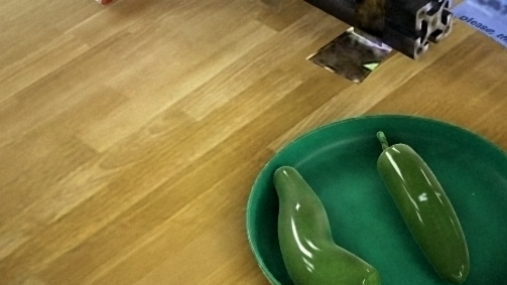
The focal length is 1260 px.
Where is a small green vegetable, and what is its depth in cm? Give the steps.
Pixel: (436, 219)
Endpoints: (402, 217), (445, 194)
Apparent size = √((445 - 402)² + (217 - 194)²) = 49 px
Actual size ≈ 3.0 cm
Distance = focal length × actual size / apparent size = 1260 × 3.0 / 49 = 77.1 cm
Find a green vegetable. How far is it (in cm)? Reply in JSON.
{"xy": [312, 272], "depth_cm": 73.3}
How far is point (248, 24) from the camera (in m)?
0.96
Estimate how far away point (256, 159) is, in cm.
85.2
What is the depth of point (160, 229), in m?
0.81
